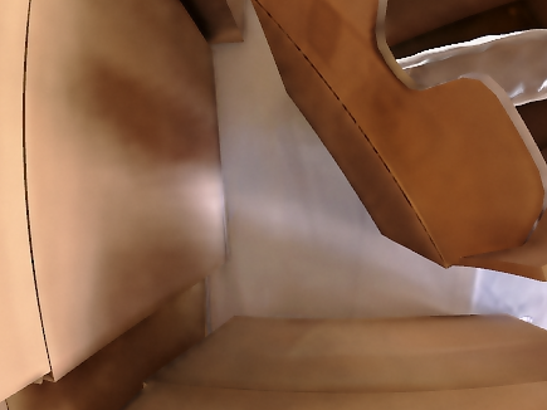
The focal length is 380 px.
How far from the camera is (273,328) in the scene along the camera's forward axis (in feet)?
0.617

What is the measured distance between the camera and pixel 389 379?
0.111 m

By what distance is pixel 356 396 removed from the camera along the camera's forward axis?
0.094m

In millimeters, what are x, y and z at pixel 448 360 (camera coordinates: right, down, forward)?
(67, 56, 126)

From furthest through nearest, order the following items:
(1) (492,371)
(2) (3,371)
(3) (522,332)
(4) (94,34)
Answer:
1. (3) (522,332)
2. (1) (492,371)
3. (4) (94,34)
4. (2) (3,371)

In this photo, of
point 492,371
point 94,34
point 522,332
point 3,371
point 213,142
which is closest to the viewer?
point 3,371

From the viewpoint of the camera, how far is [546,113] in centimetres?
19.2

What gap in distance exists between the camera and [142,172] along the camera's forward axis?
10.9 centimetres

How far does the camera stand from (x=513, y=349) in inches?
5.14

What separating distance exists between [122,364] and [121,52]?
0.101 meters

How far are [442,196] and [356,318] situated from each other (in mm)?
149

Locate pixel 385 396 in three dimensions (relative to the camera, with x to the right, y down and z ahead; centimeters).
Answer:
(3.2, 5.1, 9.3)

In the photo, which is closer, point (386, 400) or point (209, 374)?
point (386, 400)

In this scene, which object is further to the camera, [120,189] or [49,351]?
[120,189]

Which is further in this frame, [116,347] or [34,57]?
[116,347]

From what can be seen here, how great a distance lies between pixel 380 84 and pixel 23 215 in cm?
7.3

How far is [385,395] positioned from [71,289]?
0.278ft

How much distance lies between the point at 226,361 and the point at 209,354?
12 millimetres

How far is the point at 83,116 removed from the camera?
7.8cm

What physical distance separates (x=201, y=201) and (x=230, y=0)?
103mm

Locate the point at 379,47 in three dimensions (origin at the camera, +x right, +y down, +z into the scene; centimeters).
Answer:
(2.0, -3.0, 6.7)

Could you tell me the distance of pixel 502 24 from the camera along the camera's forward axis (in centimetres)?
19.5

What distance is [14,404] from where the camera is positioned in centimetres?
6.4
